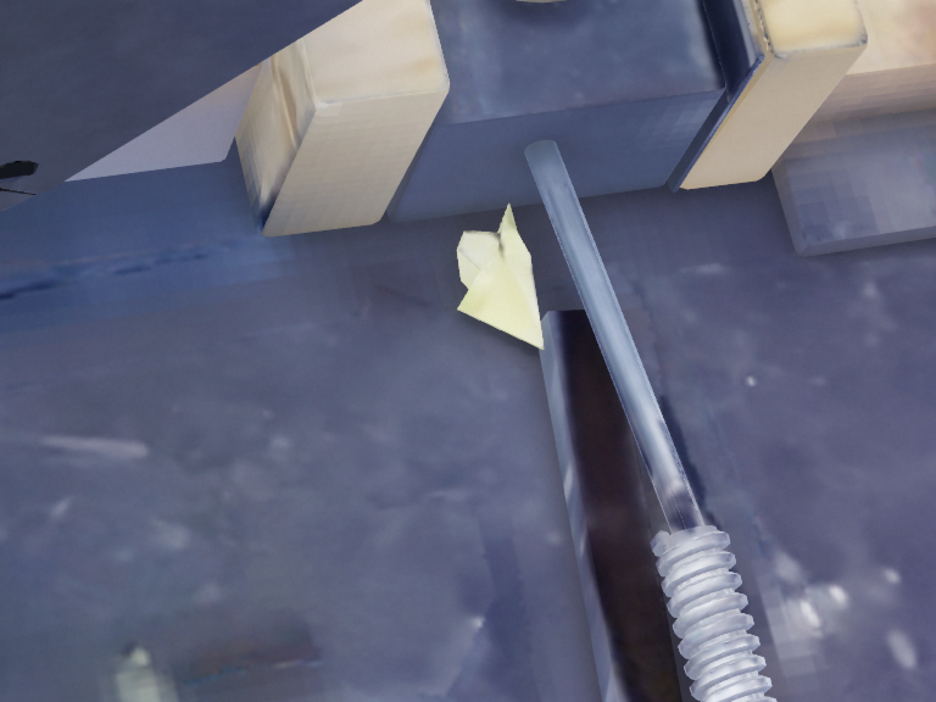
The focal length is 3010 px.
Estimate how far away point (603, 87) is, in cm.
52.6
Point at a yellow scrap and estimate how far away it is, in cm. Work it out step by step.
Position in the image: (483, 261)
Edges: (465, 285), (533, 275)
Size in pixels = √((533 − 465)² + (285 − 275)²) = 69 px
Actual size ≈ 1.3 cm
Depth = focal length × actual size ÷ size in pixels = 3010 × 1.3 ÷ 69 = 56.7 cm
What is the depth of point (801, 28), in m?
0.52
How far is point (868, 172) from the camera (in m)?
0.58
